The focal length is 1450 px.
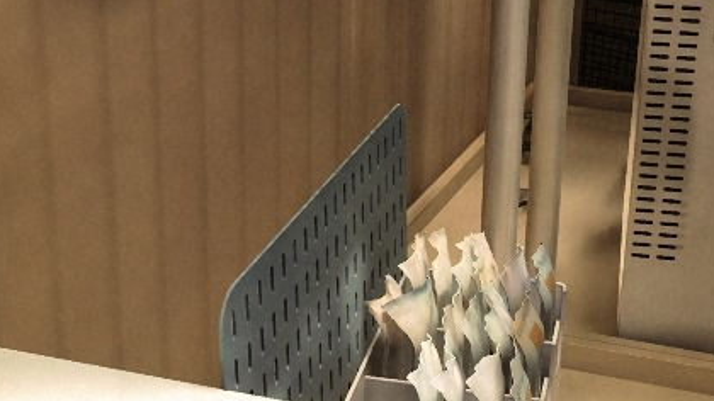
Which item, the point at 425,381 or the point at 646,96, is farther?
the point at 646,96

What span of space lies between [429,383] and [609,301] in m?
0.904

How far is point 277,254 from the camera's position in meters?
0.678

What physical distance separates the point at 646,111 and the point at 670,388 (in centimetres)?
26.3

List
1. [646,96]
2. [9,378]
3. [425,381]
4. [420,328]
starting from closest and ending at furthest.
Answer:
[9,378] → [425,381] → [420,328] → [646,96]

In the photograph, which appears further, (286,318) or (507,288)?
(507,288)

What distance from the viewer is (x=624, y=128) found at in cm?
210.7

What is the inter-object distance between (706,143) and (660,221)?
8.7cm

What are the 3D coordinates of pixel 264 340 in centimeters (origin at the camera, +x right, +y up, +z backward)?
(-4.3, -6.5, -67.0)

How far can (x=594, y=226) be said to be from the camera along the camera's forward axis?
5.743 feet

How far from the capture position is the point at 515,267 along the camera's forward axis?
795 millimetres

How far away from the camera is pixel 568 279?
5.266 ft

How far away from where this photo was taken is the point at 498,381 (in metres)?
0.678

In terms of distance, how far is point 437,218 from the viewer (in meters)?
1.768

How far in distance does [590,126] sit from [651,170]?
0.767 metres

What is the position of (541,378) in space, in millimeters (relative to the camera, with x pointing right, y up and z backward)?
(98, -94, -773)

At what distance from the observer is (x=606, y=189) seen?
1.870 m
